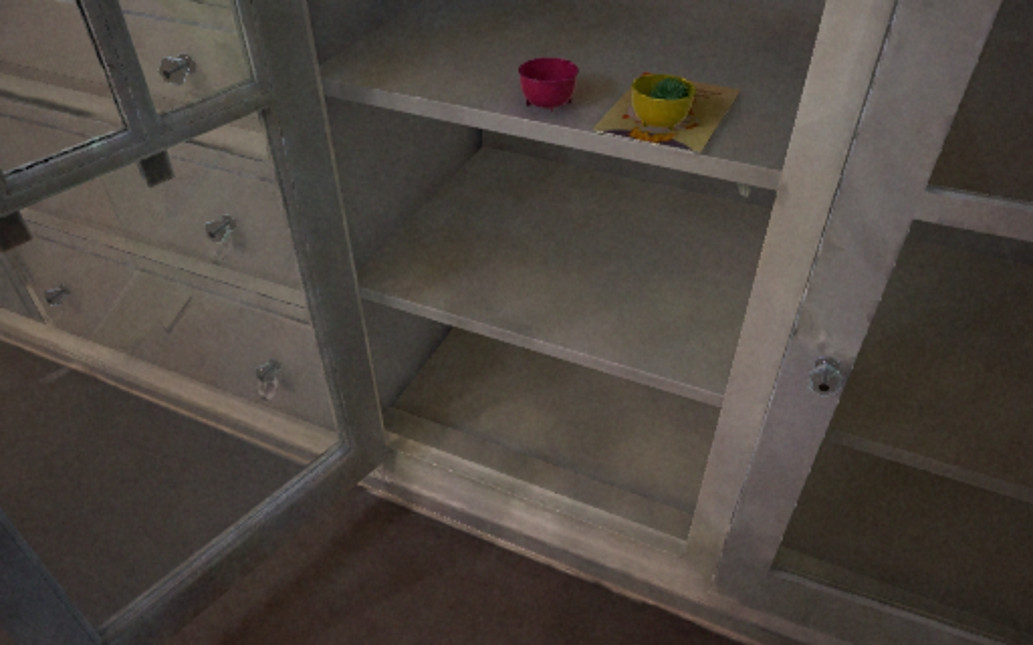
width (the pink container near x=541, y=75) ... 2.1 inches
